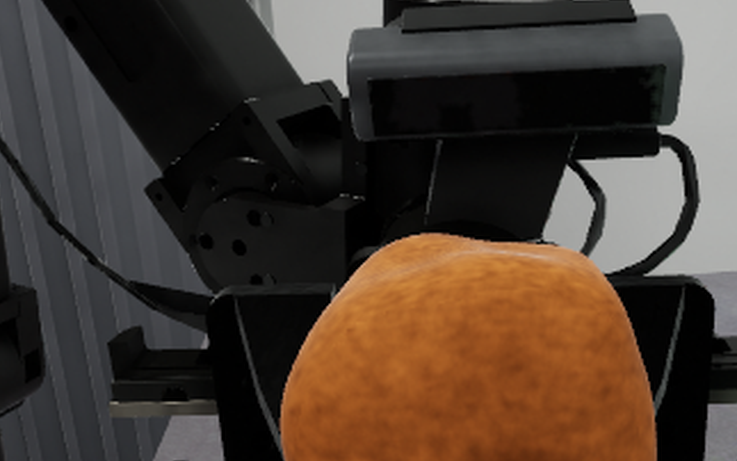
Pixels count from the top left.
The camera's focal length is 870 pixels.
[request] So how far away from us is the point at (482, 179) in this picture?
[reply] 24.2 cm.
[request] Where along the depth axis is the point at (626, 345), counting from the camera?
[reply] 11.0 cm.
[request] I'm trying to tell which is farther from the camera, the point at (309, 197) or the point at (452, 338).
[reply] The point at (309, 197).
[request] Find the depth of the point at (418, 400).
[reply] 10.7 cm.
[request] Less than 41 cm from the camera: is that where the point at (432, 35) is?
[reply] Yes.
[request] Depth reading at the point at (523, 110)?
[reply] 22.3 cm.
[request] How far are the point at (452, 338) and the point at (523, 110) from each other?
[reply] 12.7 cm.
